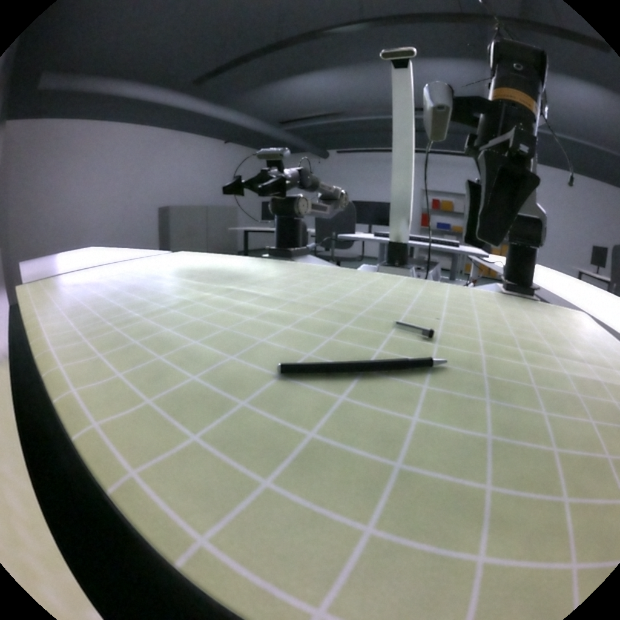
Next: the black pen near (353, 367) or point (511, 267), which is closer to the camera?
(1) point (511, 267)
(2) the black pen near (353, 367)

2

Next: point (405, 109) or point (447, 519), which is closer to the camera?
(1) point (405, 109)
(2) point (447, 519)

2

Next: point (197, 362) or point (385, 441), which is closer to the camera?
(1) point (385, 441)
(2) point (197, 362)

1

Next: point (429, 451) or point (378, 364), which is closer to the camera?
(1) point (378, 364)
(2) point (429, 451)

2

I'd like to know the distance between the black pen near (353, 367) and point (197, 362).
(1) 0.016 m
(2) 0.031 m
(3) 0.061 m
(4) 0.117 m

4

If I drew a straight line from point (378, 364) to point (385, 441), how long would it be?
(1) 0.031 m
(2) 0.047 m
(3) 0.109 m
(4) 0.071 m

4

